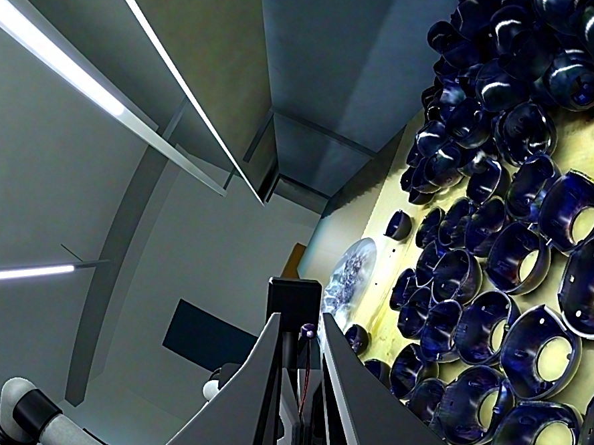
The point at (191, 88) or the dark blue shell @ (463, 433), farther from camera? point at (191, 88)
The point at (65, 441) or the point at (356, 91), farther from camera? point at (356, 91)
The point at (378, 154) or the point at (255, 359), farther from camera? point at (378, 154)
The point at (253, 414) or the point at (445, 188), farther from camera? point at (445, 188)
